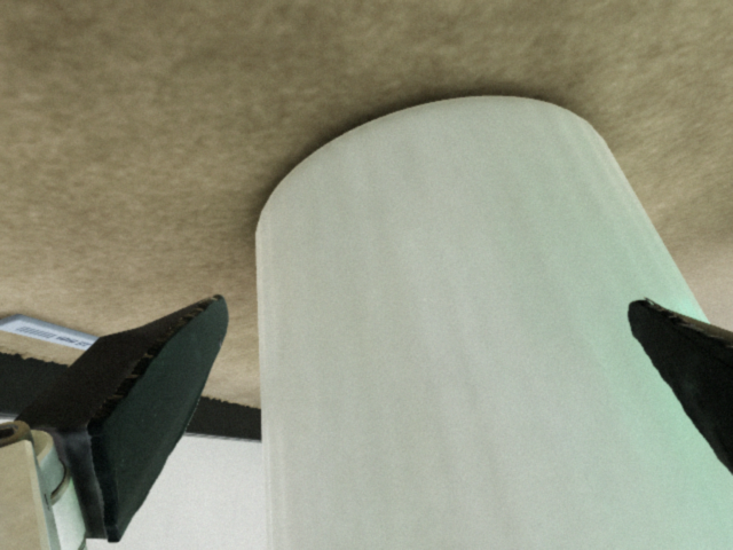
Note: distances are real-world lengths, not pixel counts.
the point at <235, 374> / the point at <514, 264> distance: 465 millimetres
distance from camera to the point at <206, 92>: 201 millimetres
the point at <25, 219> distance from lens: 253 millimetres
the point at <116, 185> z-depth: 242 millimetres
depth at the point at <149, 311>: 380 millimetres
farther of the point at <514, 264> and the point at <589, 430>: the point at <514, 264>
